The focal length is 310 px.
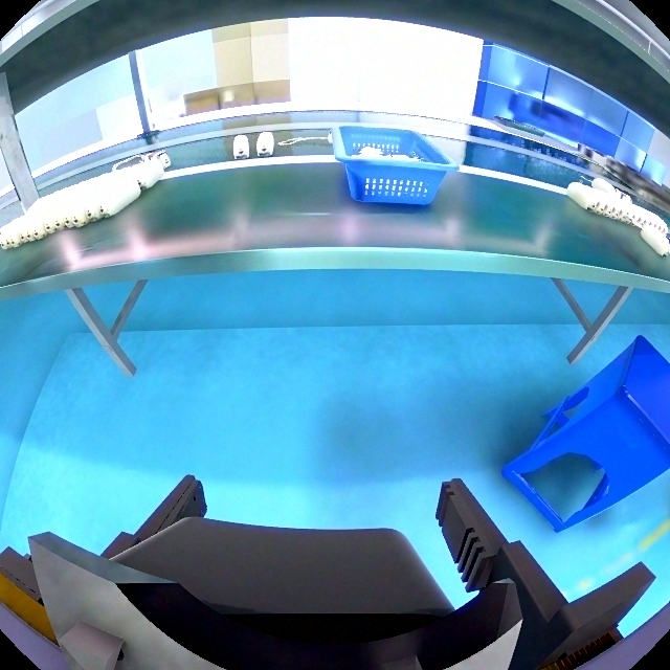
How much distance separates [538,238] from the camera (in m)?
0.358

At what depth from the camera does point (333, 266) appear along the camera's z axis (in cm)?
32.9

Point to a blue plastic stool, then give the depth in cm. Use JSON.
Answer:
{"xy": [625, 441], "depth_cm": 43.5}

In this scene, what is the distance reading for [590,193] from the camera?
1.493 feet

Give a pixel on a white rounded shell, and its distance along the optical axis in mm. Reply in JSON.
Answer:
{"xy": [118, 197], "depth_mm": 397}

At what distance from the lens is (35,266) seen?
321mm

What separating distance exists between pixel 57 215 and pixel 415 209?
0.622 meters

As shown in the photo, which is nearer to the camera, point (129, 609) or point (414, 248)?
point (129, 609)

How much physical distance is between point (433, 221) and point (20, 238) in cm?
79.2

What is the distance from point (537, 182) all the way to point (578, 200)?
10.7 centimetres

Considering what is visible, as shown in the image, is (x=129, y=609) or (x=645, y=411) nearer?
(x=129, y=609)

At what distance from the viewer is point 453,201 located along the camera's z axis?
1.343 feet

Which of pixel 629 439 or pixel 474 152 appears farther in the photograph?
pixel 474 152

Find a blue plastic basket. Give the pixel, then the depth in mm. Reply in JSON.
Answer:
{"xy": [411, 141], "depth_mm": 467}

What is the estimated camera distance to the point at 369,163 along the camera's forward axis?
320 millimetres

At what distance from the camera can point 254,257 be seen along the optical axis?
314 mm

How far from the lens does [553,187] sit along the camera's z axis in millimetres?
541

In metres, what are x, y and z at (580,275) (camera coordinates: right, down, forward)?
(0.352, -0.085, 0.337)

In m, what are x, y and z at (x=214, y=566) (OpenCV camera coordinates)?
(-0.008, 0.015, 0.015)
